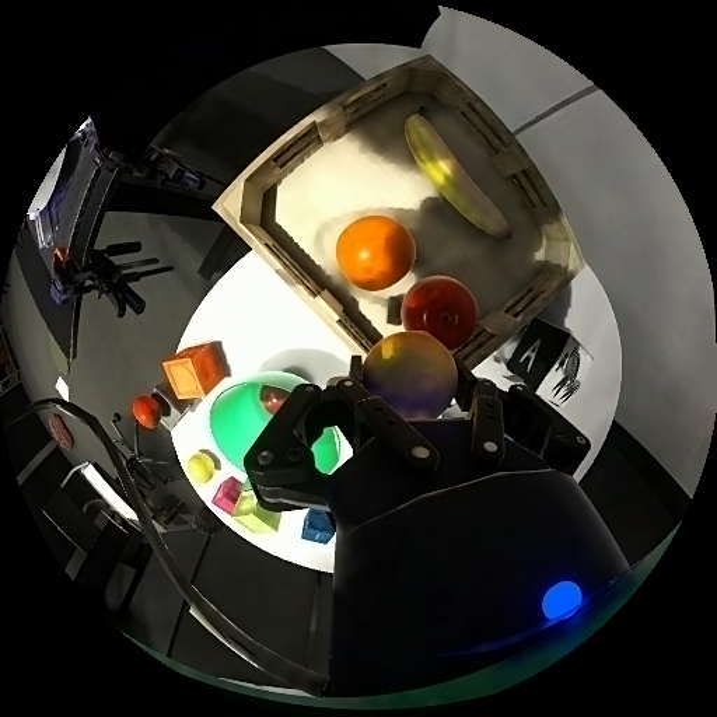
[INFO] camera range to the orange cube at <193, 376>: 256 mm
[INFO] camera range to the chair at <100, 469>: 811 mm
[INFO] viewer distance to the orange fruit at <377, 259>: 185 mm
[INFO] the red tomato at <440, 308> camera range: 201 mm
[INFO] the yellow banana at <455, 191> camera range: 191 mm
